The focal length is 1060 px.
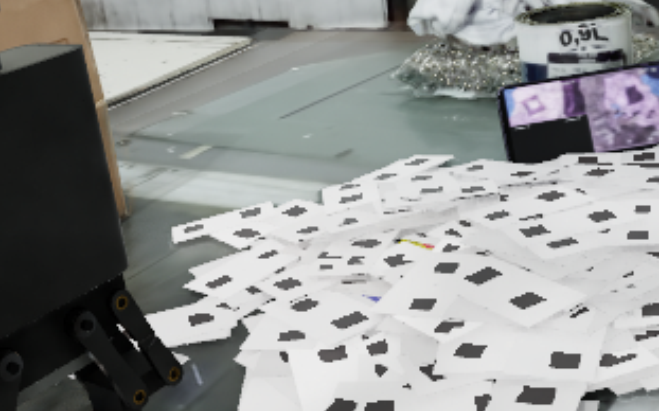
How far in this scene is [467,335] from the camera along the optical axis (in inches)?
24.93

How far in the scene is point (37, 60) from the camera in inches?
15.33

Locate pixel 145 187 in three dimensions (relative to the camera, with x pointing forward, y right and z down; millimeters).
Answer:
(1047, -183, -19)

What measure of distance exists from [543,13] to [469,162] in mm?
169

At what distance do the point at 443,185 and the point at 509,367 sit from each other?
288 mm

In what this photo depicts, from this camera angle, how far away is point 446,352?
0.619m

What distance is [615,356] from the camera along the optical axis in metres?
0.593

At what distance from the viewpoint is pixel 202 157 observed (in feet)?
3.642

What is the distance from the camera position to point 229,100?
4.340 feet

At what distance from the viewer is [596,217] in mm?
740

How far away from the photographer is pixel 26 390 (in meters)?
0.411

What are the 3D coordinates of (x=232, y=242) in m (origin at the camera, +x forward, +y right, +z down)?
(0.854, -0.079, 0.029)

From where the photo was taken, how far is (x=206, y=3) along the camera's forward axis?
6.110 feet

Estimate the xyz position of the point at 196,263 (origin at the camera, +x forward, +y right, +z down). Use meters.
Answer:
(0.842, -0.106, 0.045)
